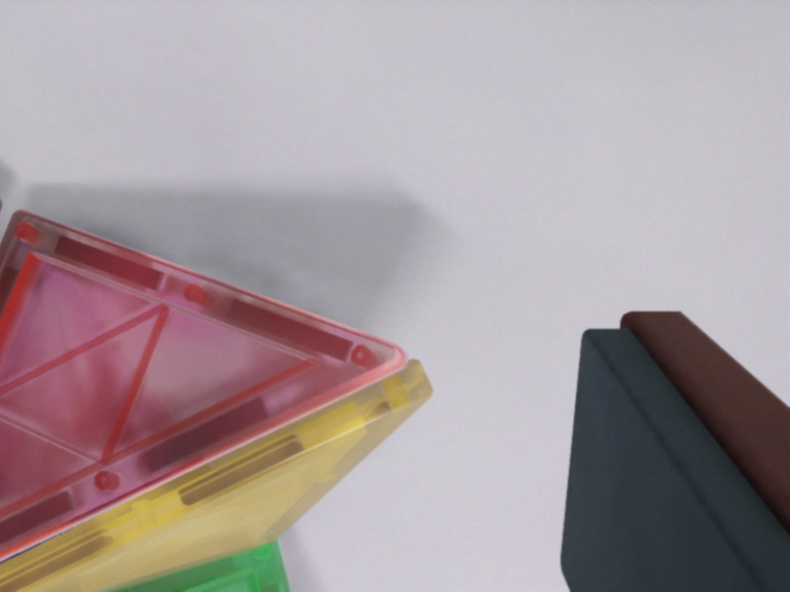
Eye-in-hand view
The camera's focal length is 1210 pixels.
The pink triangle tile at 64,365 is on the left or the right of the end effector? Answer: left
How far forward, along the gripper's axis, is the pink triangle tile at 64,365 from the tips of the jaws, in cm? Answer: 9.6
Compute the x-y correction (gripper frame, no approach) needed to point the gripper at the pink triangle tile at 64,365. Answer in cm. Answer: left 2.7, then down 3.6
